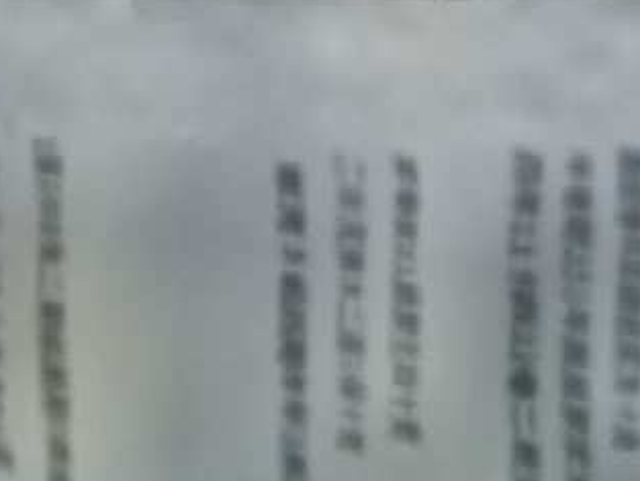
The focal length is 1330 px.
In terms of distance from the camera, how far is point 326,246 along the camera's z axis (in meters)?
0.106

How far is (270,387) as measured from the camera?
108 millimetres

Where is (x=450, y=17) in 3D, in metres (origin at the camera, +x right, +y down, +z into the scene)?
(0.010, -0.017, 0.102)

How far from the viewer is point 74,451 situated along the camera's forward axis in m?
0.110

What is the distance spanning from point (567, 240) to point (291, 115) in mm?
24

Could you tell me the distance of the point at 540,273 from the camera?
0.339ft

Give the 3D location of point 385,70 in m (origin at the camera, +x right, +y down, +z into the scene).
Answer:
(0.005, -0.013, 0.103)

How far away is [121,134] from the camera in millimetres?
107

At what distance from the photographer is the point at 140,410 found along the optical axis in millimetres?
109

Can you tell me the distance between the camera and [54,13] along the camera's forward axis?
4.18 inches

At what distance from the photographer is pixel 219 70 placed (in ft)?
0.346

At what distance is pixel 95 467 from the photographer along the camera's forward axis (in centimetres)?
11.0

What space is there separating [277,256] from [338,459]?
17 millimetres

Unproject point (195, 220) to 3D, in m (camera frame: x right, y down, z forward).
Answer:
(-0.010, -0.002, 0.107)
